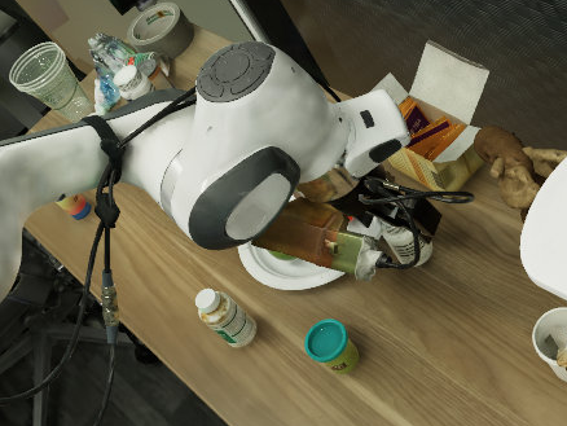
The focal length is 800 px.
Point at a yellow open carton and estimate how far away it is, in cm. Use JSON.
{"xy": [449, 92], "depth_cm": 98.5}
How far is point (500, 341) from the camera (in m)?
0.88
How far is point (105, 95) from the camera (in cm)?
136.5
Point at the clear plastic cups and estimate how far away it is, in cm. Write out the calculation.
Position in the image: (27, 69)
Edge pixels: (15, 85), (56, 44)
Span in pixels = √((56 - 15)² + (85 - 44)²) = 58 px
Physical span ≈ 9.5 cm
Distance from the camera = focal length × physical span / span in pixels = 800 × 9.5 / 58 = 131.0 cm
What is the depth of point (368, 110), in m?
0.77
